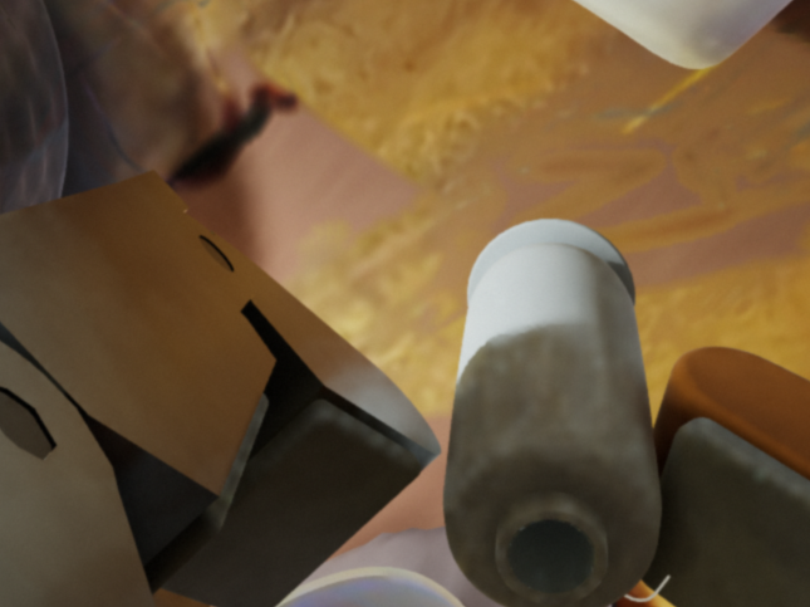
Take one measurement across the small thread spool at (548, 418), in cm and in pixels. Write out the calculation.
Physical size ≈ 2.4 cm
Edge pixels: (449, 430), (650, 406)
Size in the image = √((650 - 449)² + (430 - 406)²) = 202 px
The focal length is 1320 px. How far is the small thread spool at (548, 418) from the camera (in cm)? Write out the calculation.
Depth = focal length · physical size / size in the image = 1320 · 2.4 / 202 = 15.7 cm
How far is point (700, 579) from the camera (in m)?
0.145
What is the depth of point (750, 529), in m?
0.139
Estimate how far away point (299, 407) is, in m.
0.133
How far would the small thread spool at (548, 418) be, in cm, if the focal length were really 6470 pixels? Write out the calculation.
Depth = focal length · physical size / size in the image = 6470 · 2.4 / 202 = 76.9 cm
